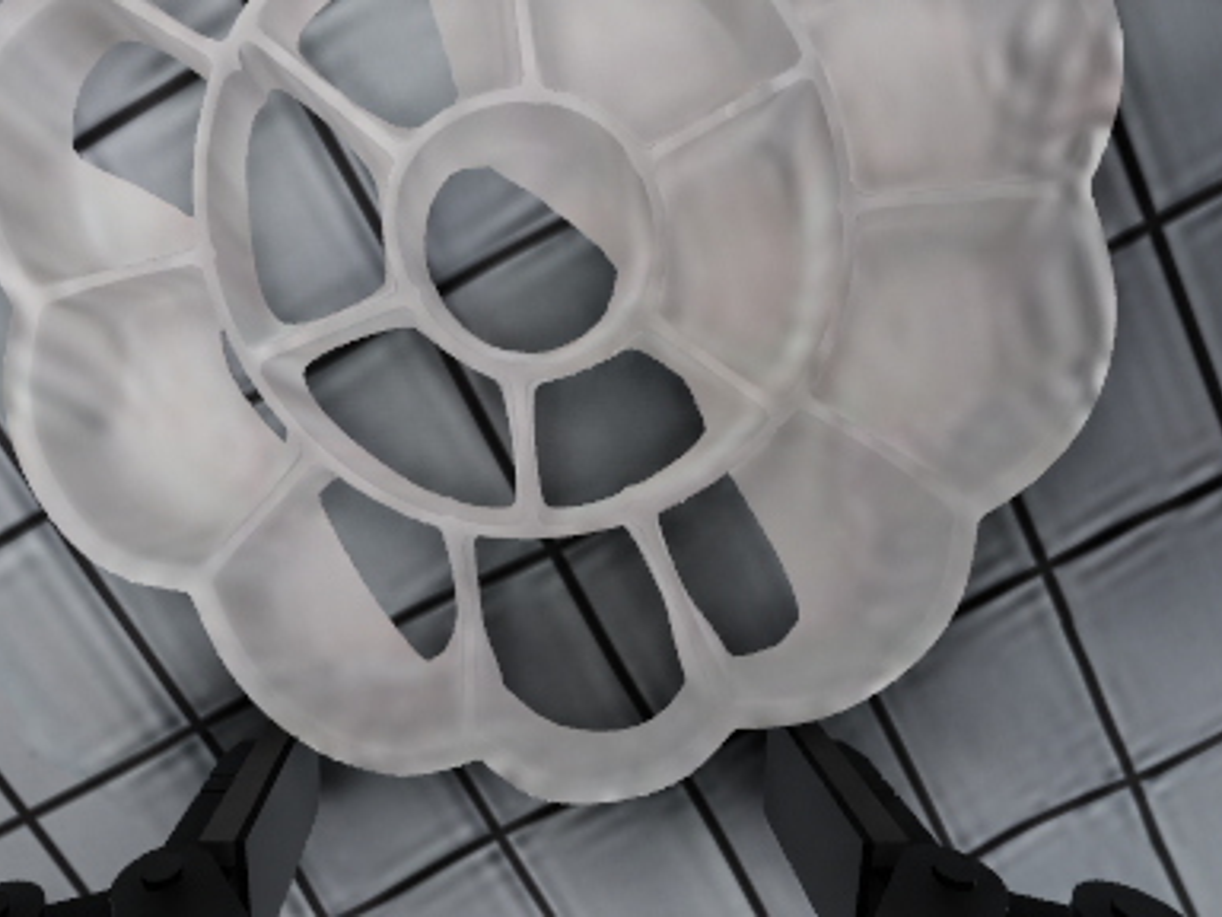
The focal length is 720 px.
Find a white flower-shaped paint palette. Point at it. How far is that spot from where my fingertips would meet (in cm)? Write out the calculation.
Where the fingertips would meet: pixel (539, 737), depth ≈ 14.4 cm
White flower-shaped paint palette: pixel (914, 205), depth ≈ 11.1 cm
Forward = object depth - fingertip depth = 11.1 - 14.4 = -3.3 cm
Right of the fingertips ≈ 5.6 cm
Down from the fingertips ≈ -9.4 cm
Straight-line distance = √(forward² + right² + down²) = √((-3.3)² + 5.6² + (-9.4)²) = 11.4 cm
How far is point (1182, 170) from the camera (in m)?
0.122
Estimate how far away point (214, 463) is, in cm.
12.8
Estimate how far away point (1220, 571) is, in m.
0.135
